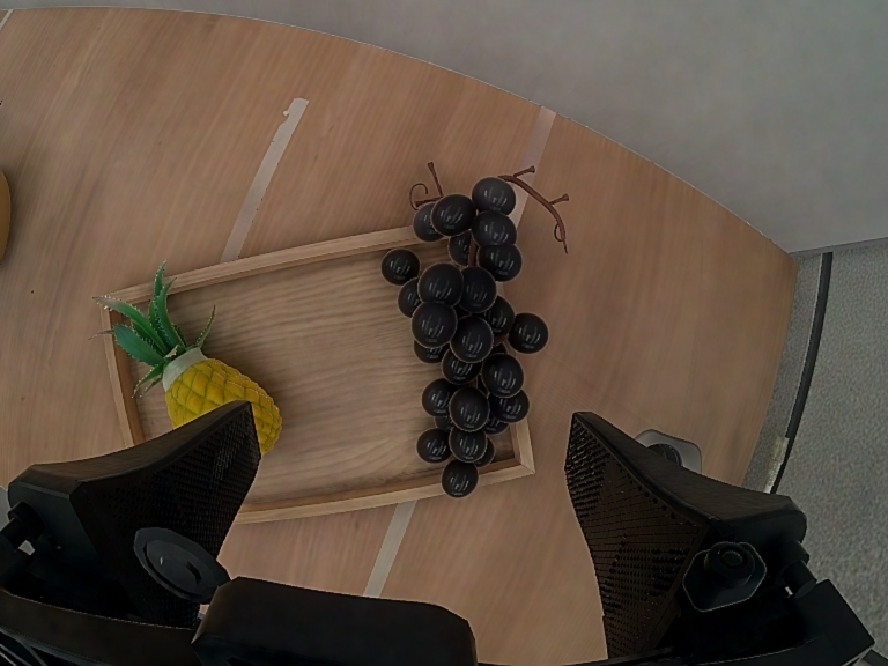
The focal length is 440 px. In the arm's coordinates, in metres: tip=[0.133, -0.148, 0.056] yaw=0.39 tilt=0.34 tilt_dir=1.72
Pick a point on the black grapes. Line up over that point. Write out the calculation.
Black grapes: pixel (465, 349)
Spot straight below the gripper: (403, 377)
Error right in the image ≈ 0.026 m
Error up in the image ≈ 0.021 m
Image right, in the arm's axes = (cos(yaw), sin(yaw)) = (cos(0.39), sin(0.39)) = (0.925, 0.380)
Image up, in the arm's axes = (-sin(yaw), cos(yaw)) = (-0.380, 0.925)
Move = error right × image right + error up × image up = 0.026 × (0.925, 0.380) + 0.021 × (-0.380, 0.925) = (0.016, 0.029) m
New position = tip + move = (0.133, -0.148) + (0.016, 0.029) = (0.149, -0.119) m
Length of the move = √(0.016² + 0.029²) = 0.033 m
Lined up before the move (within 0.02 m)? 0.033 ≥ 0.02, so no
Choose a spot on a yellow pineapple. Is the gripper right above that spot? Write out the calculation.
Yellow pineapple: pixel (177, 365)
Spot straight below the gripper: (403, 377)
Error right in the image ≈ -0.127 m
Error up in the image ≈ 0.005 m
Image right, in the arm's axes = (cos(yaw), sin(yaw)) = (cos(0.39), sin(0.39)) = (0.925, 0.380)
Image up, in the arm's axes = (-sin(yaw), cos(yaw)) = (-0.380, 0.925)
Move = error right × image right + error up × image up = -0.127 × (0.925, 0.380) + 0.005 × (-0.380, 0.925) = (-0.119, -0.044) m
New position = tip + move = (0.133, -0.148) + (-0.119, -0.044) = (0.014, -0.192) m
Length of the move = √((-0.119)² + (-0.044)²) = 0.127 m
Lined up (within 0.02 m)? 0.127 ≥ 0.02, so no
